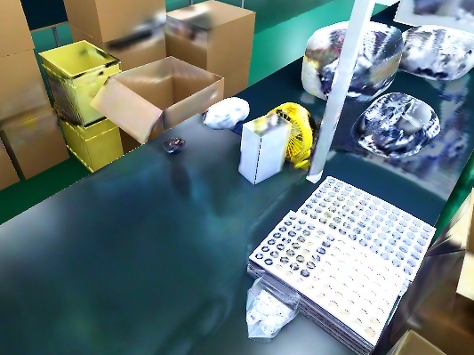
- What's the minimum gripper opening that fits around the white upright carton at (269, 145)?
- 0.20 metres
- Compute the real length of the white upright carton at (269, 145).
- 0.30 metres
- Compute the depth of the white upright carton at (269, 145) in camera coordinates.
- 1.37 metres
